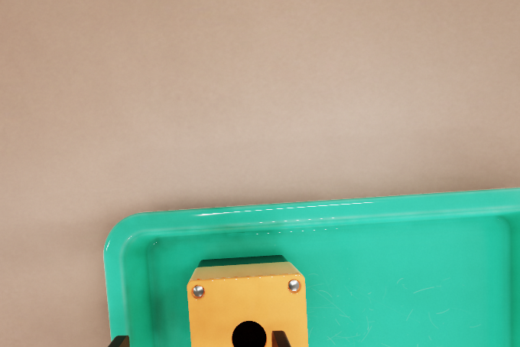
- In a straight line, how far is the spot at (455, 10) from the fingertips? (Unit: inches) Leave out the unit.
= 12.0
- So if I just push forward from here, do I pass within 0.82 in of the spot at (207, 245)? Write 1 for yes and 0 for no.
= 0
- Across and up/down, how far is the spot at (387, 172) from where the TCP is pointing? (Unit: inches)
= right by 5.6 and up by 3.8
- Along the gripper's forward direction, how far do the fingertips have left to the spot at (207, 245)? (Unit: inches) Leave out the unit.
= 3.5
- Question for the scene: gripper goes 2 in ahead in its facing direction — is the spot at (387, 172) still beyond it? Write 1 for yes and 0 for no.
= 1
